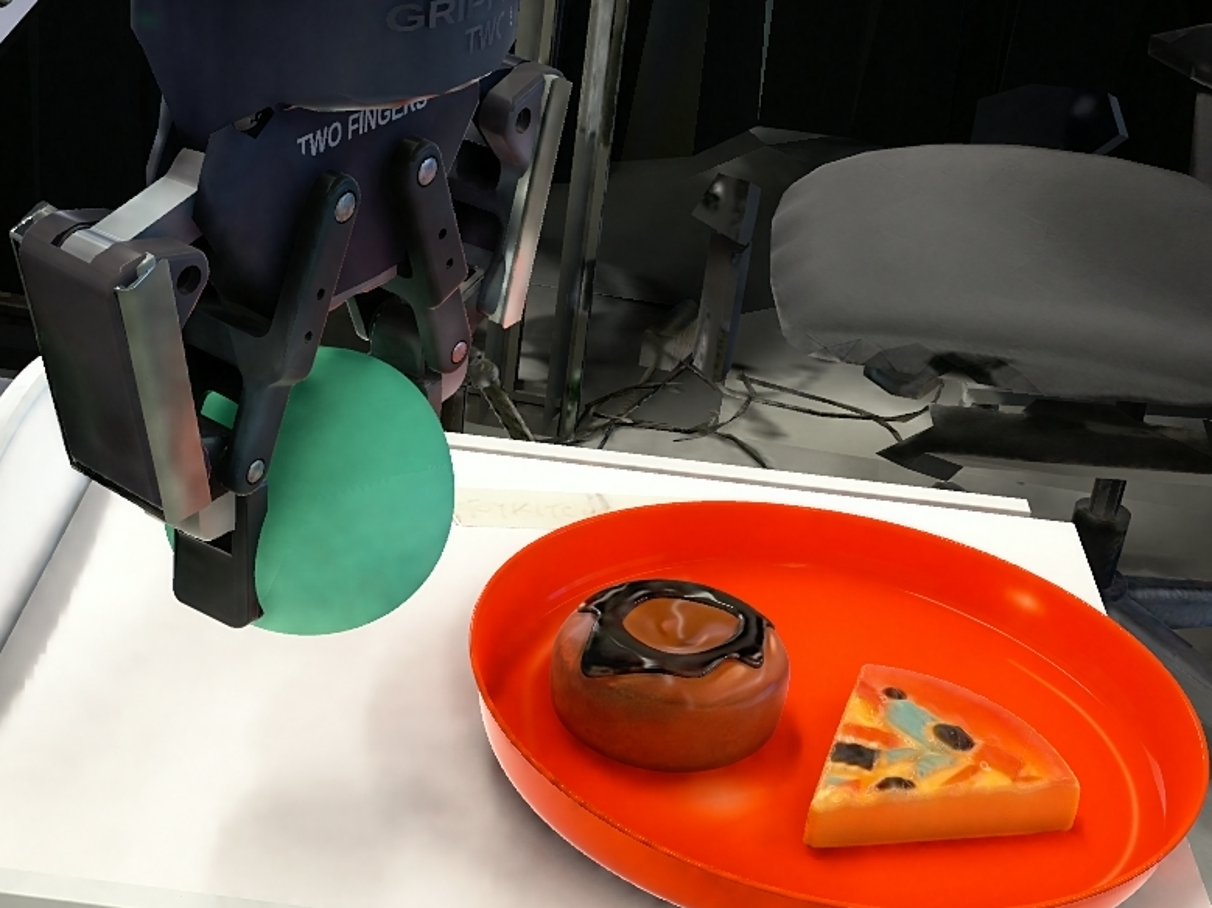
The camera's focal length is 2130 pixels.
From this photo, how wide is the brown donut toy at (632, 653)? Use a full sentence.
Answer: The width of the brown donut toy at (632, 653) is 2.3 inches.
Check which of the green ball toy at (332, 534) and the brown donut toy at (632, 653) is farther from the camera. Use a full sentence.
Answer: Seen from the camera, of the green ball toy at (332, 534) and the brown donut toy at (632, 653) the further one is the brown donut toy.
Quick one: depth of the toy pizza slice at (980, 761)? Use a full sentence.
Answer: The distance between the camera and the toy pizza slice at (980, 761) comes out to 19.9 inches.
